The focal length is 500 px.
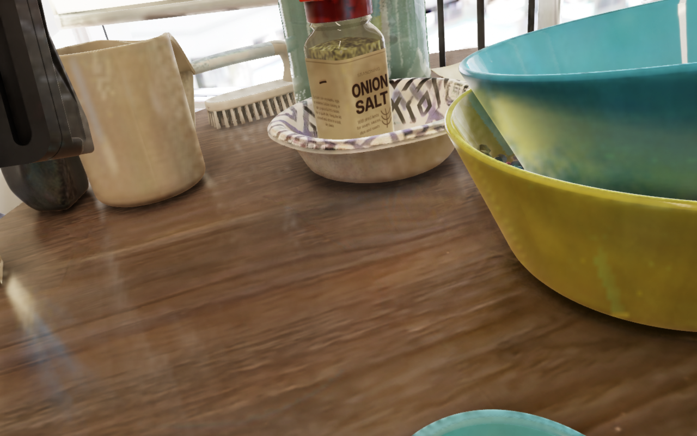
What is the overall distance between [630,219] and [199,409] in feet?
0.494

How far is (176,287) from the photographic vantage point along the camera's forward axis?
0.811 feet

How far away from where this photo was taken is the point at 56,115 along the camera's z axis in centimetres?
9.9

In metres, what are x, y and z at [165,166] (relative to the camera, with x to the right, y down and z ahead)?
(-0.121, -0.034, 0.332)

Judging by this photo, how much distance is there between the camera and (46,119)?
9.4 centimetres

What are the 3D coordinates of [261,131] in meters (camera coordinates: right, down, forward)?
(-0.081, -0.080, 0.461)

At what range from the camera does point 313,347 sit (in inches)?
7.72

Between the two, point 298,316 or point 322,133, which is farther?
point 322,133

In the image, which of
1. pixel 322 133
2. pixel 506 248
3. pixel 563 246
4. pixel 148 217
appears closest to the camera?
pixel 563 246

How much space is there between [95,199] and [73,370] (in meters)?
0.195

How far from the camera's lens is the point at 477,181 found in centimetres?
18.9

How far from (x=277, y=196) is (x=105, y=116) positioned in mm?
115

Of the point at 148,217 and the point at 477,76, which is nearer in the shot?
the point at 477,76

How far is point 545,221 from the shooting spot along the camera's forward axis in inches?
6.35

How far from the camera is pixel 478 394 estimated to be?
0.166 meters

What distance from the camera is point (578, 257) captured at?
0.164 m

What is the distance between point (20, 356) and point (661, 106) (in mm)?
253
